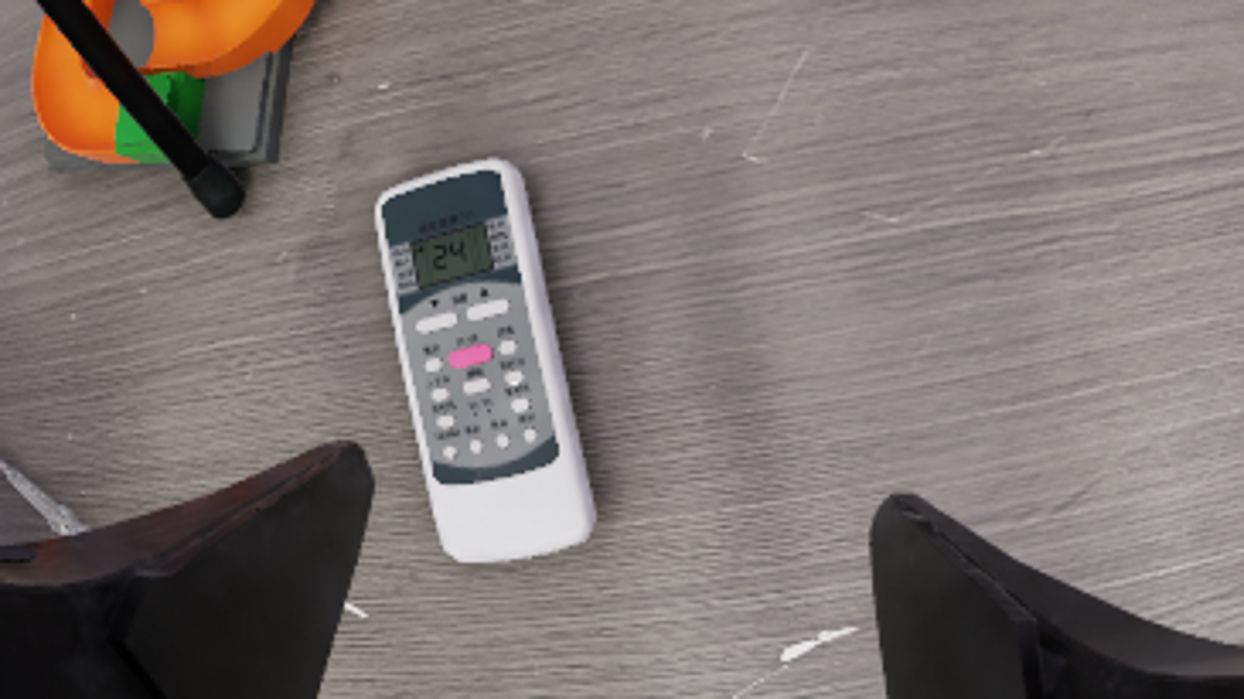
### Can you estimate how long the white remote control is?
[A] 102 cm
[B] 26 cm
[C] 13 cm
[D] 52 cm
[C] 13 cm

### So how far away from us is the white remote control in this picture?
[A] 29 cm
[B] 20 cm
[A] 29 cm

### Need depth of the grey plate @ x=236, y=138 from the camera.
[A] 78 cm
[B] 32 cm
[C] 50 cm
[B] 32 cm

